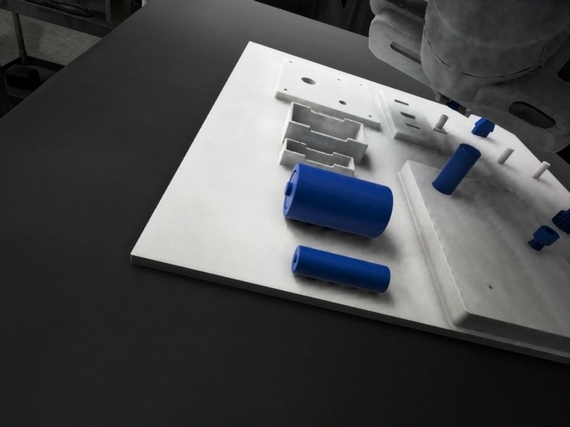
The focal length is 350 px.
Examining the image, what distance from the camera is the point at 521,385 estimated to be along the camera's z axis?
0.18 metres

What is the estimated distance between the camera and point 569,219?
0.30 m

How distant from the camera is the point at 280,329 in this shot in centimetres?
16.1

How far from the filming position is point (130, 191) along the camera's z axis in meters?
0.20

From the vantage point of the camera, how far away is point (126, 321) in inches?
5.65

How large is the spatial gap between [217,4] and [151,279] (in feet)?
1.85

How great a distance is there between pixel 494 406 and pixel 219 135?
23.1 cm

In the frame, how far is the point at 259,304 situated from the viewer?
0.550ft

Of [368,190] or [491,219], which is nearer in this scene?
[368,190]

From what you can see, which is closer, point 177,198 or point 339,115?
point 177,198

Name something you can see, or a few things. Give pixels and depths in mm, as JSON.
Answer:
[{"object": "small blue block", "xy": [487, 125], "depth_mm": 422}, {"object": "thin blue cylinder", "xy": [309, 266], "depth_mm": 172}, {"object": "blue peg", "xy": [446, 186], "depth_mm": 260}, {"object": "large blue cylinder", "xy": [334, 203], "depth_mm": 193}, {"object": "small blue bolt", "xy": [543, 240], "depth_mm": 234}]

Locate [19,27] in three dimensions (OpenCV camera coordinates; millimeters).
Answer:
(-1153, -810, 1508)

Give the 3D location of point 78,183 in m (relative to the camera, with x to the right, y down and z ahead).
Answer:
(-0.114, -0.017, 0.193)

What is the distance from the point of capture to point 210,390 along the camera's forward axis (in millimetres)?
133

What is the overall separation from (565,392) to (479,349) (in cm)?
4.7

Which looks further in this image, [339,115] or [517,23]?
[339,115]

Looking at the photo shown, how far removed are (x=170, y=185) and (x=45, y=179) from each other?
0.07 m

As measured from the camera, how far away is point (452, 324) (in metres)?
0.18
